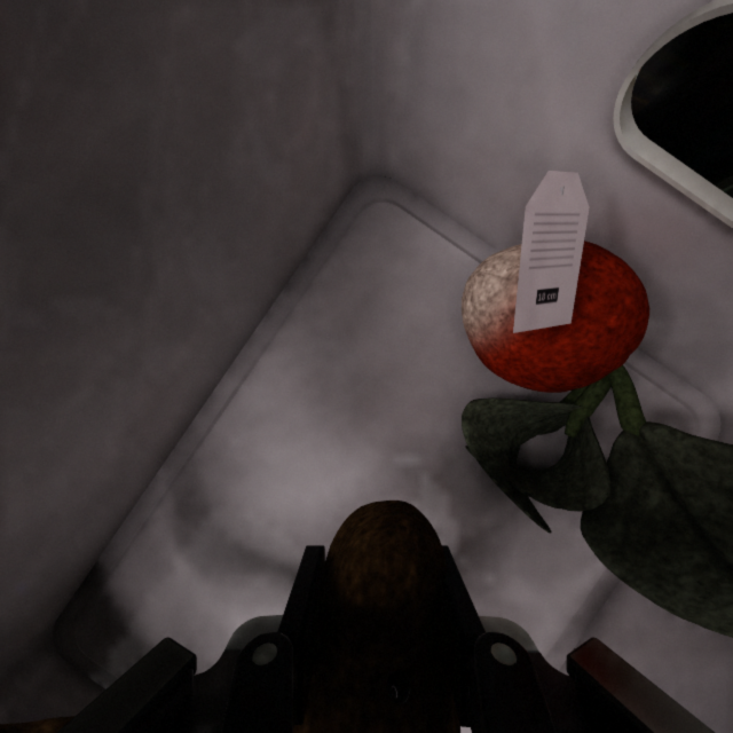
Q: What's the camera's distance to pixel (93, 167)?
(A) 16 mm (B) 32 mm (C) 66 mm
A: C
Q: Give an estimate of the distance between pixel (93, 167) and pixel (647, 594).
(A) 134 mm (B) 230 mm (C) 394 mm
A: B
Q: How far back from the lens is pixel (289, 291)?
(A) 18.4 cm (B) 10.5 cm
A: A
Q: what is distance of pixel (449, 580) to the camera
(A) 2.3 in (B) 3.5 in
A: B
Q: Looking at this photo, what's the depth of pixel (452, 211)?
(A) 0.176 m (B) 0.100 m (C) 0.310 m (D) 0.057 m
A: A
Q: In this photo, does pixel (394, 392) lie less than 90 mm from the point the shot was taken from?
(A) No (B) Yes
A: A
